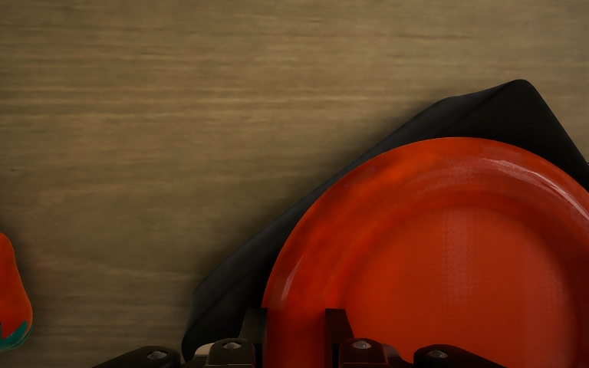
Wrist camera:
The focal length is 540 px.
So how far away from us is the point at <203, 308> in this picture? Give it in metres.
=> 0.197 m
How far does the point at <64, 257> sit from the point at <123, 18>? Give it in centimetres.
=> 11.3 cm
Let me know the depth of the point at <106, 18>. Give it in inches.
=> 9.7 in
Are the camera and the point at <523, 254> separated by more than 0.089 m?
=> yep
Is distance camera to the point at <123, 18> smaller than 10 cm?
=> nope
